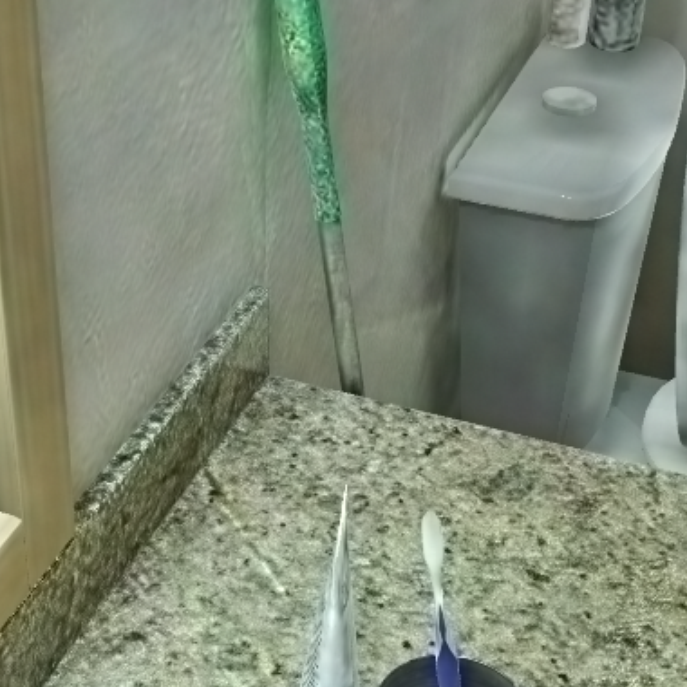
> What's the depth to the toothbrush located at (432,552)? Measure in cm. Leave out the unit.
81.2
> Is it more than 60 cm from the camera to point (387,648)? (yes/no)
yes
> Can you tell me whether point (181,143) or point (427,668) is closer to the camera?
point (427,668)
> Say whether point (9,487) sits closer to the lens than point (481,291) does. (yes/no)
yes
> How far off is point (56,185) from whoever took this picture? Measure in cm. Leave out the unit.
86.0
